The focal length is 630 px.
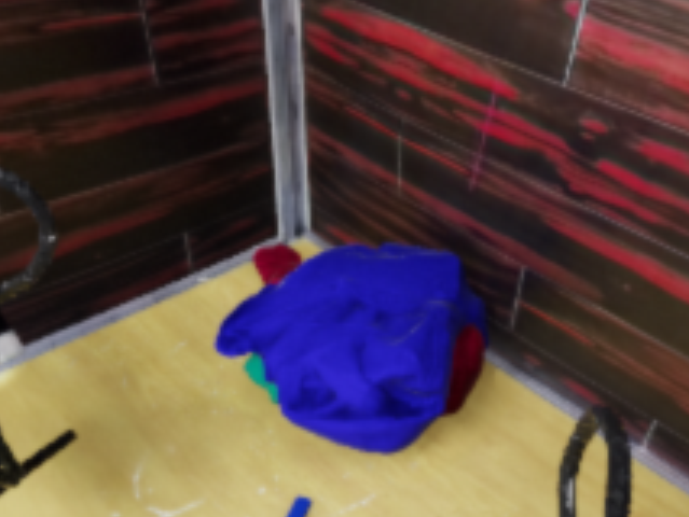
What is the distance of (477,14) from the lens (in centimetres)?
70.6

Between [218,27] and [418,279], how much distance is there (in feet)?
1.425

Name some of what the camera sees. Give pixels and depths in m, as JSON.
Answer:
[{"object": "blue cloth", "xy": [370, 382], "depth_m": 0.652}]

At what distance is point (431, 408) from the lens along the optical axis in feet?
2.207

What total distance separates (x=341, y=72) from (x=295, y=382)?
0.453 m

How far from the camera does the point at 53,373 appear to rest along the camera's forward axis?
823mm

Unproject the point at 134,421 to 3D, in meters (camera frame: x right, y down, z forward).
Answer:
(-0.242, 0.201, 0.758)

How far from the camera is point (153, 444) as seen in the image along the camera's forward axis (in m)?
0.731

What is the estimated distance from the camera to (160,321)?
0.908 m

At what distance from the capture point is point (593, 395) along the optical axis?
76.7cm

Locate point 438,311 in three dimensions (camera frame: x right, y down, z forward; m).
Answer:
(0.111, 0.067, 0.709)

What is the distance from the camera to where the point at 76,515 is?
0.654 m

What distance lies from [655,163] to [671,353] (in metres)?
0.214

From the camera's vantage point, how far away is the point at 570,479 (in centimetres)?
33.5
